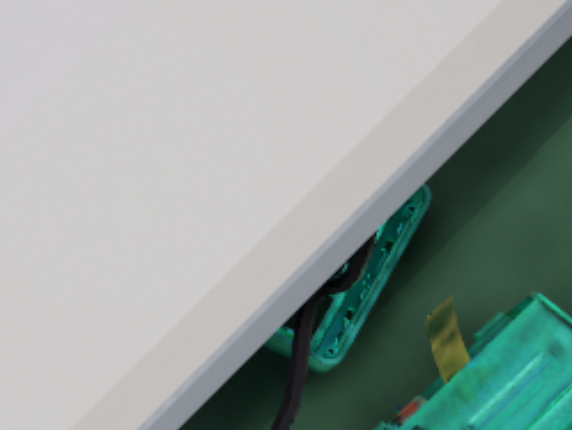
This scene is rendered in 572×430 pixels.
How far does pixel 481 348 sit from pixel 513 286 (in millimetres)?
44

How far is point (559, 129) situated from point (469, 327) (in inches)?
3.36

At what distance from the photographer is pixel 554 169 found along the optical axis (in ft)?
7.15

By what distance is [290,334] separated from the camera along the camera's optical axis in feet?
7.00

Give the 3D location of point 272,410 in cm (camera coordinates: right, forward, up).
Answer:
(-0.5, 213.6, -6.8)

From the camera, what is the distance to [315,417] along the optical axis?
213.4 centimetres

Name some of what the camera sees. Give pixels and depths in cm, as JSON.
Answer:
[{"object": "black cord", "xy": [292, 394], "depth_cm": 172.2}]

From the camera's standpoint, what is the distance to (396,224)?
2.17 m

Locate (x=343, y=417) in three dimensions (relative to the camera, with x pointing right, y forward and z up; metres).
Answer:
(0.020, 2.133, -0.070)

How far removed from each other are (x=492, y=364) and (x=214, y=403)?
4.25 inches

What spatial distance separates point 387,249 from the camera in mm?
2158

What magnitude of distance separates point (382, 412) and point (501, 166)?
10.6 centimetres

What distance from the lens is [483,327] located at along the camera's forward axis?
2.13 metres

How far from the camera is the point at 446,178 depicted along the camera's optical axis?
2179 mm

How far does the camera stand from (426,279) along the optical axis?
7.082ft
